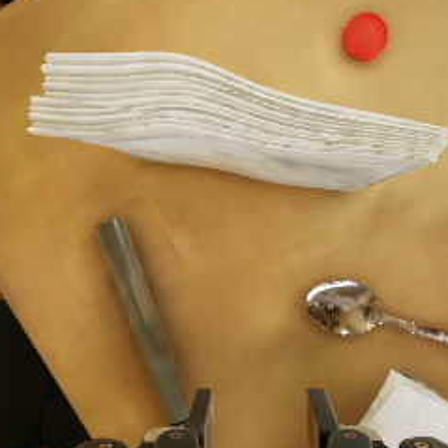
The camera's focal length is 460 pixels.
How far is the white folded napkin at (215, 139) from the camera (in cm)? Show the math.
Real span ~ 15.6 cm
Opposite edges: (28, 114), (410, 165)
Span in the image = sqrt((410 - 28)**2 + (165 - 114)**2) = 385 px
Distance = focal length * real span / span in the image = 460 * 15.6 / 385 = 18.6 cm
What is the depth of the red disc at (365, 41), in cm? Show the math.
Real span ~ 3.4 cm
Opposite edges: (365, 11), (365, 61)
Span in the image = 61 - 11 = 50 px
Distance = focal length * real span / span in the image = 460 * 3.4 / 50 = 31.3 cm
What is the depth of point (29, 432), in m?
1.169
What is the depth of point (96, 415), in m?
0.376
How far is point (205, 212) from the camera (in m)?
0.351
